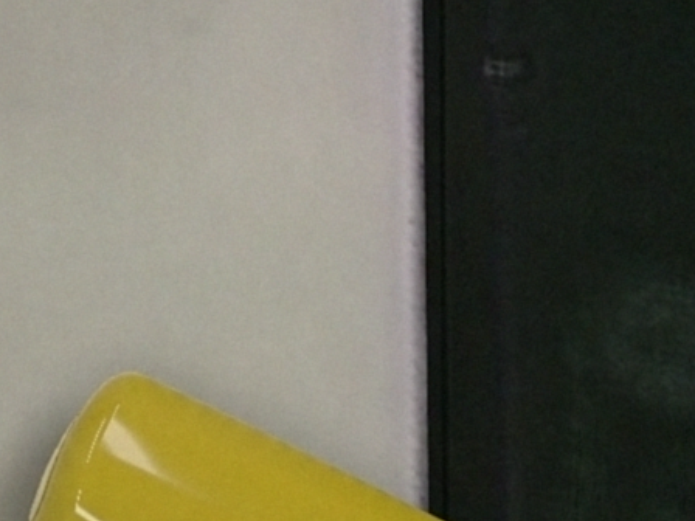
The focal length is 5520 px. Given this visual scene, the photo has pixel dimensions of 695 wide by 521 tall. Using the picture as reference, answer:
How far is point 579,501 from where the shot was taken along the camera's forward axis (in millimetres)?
555

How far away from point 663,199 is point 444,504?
0.048 metres

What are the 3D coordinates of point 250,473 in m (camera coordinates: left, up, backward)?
(0.009, -0.020, -0.520)

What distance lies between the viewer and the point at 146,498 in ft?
1.690

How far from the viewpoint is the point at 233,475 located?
519 mm

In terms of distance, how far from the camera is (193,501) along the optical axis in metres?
0.516

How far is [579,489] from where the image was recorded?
0.556 m

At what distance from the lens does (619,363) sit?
56.6cm

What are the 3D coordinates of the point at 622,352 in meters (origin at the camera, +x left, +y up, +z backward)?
(-0.028, -0.009, -0.567)

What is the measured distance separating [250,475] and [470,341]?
0.049 metres

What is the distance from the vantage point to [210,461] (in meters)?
0.519

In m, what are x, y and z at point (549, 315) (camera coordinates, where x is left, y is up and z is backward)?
(-0.021, -0.006, -0.567)

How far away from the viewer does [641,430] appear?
0.562 meters

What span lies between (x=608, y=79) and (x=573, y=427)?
0.147 ft

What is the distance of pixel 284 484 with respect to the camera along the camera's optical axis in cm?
52.1
